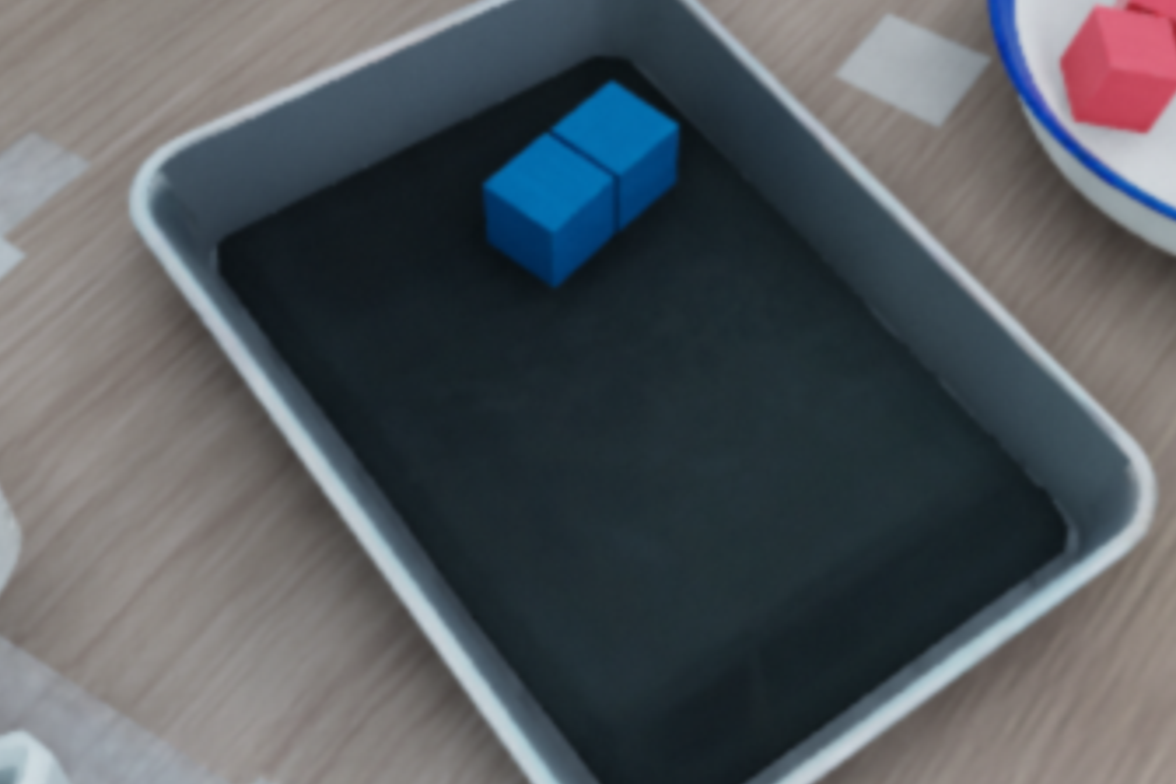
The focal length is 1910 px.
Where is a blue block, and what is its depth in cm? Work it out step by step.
Location: (645, 173)
Endpoints: (585, 101), (661, 195)
Span in the image = √((661 − 585)² + (195 − 101)²) = 121 px
Actual span ≈ 2.8 cm
Distance from the camera = focal length × actual span ÷ span in the image = 1910 × 2.8 ÷ 121 = 44.2 cm
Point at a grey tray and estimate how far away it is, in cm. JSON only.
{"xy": [1076, 439], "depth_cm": 39.1}
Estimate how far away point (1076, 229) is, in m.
0.449
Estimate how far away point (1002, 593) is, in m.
0.385
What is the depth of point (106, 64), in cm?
45.6
